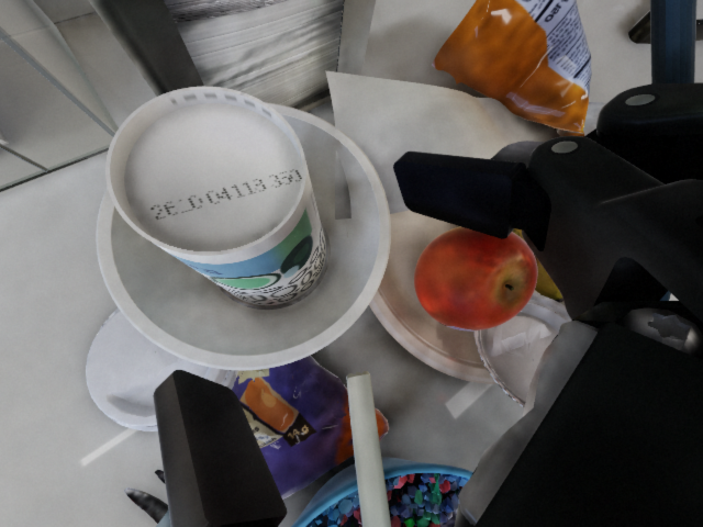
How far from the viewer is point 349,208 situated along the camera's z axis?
179 millimetres

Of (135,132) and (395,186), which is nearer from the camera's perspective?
(135,132)

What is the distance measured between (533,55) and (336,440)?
0.991 ft

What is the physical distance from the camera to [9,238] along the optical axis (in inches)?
6.73

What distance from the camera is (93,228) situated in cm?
18.0

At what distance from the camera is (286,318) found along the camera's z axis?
171 mm

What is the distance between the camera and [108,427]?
160 mm

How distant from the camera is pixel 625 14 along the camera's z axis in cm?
31.4

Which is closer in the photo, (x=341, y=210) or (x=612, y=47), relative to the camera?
(x=341, y=210)

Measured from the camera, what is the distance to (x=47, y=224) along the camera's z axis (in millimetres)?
176

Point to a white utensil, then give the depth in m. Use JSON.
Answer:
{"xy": [361, 405], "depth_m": 0.109}

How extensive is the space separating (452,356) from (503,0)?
0.25 m

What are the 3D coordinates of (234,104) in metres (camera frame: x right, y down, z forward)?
(-0.043, -0.058, 0.094)

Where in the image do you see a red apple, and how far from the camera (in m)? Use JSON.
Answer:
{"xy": [468, 284], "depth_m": 0.140}

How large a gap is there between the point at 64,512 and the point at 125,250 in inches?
6.24

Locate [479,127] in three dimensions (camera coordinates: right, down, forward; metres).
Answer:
(0.101, -0.106, 0.198)

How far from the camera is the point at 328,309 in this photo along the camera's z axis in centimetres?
15.7

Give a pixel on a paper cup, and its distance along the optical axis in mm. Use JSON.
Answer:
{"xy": [259, 200], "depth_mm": 89}

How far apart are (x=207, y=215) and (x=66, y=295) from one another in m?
0.17

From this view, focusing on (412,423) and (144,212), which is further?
(412,423)

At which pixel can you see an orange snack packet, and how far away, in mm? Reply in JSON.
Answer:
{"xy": [516, 66], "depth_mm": 195}
